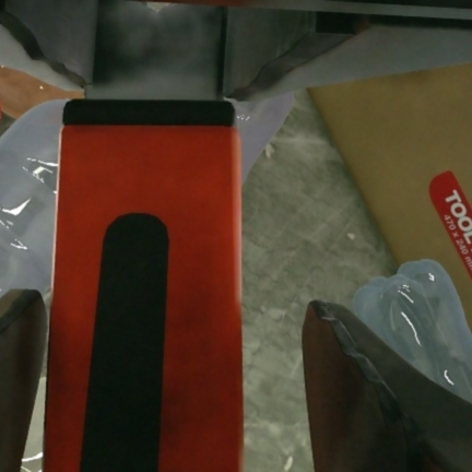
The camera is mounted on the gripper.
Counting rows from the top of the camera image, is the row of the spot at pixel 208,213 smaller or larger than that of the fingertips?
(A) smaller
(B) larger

A

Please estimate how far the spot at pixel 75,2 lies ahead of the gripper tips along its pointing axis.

1.4cm

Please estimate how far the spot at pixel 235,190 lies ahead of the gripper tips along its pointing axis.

0.8cm

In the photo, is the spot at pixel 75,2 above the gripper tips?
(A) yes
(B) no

A

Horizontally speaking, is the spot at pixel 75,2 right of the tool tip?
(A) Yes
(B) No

B

